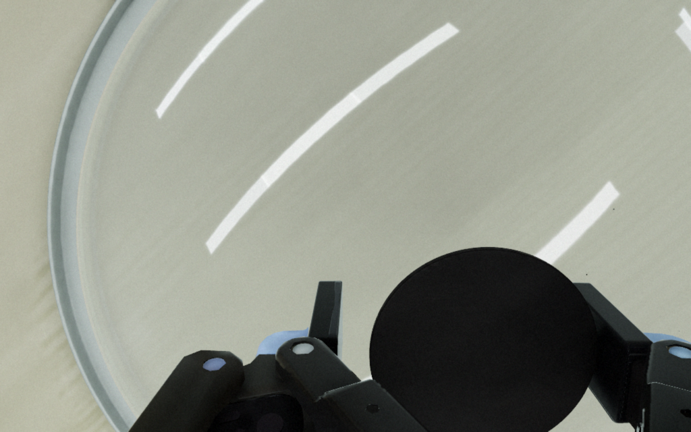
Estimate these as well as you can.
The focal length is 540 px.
> does the camera sit more than 20 cm from the point at [688, 377]
A. No
B. Yes
A
> I'm trying to tell which is farther from the camera, the point at [546, 277] or the point at [67, 231].
A. the point at [546, 277]
B. the point at [67, 231]
B
> Measure the straight-line distance from the point at [67, 231] to the point at [523, 300].
A. 9.8 cm
B. 15.1 cm
C. 23.2 cm
B
> How far is the point at [12, 165] located from the point at [688, 377]?
A. 2.4 cm
B. 10.2 cm
C. 21.1 cm
D. 4.9 cm
C
